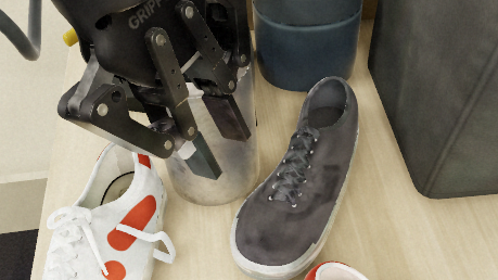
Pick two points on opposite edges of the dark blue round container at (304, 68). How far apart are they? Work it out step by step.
Physical span ≈ 12.7 cm
Edges: (254, 43), (356, 49)
Span in pixels = √((356 - 254)² + (49 - 43)²) = 102 px
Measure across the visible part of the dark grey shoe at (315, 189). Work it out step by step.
Physical span ≈ 7.9 cm
Edges: (276, 166), (340, 204)
Span in pixels = √((340 - 276)² + (204 - 166)²) = 74 px
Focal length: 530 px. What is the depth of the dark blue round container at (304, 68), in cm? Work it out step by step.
Distance = focal length · physical span / span in pixels = 530 · 12.7 / 102 = 66.0 cm
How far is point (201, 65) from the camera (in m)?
0.311
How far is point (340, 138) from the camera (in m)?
0.558
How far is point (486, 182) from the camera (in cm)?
53.8
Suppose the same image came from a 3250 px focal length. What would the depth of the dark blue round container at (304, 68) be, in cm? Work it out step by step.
Distance = focal length · physical span / span in pixels = 3250 · 12.7 / 102 = 404.7 cm
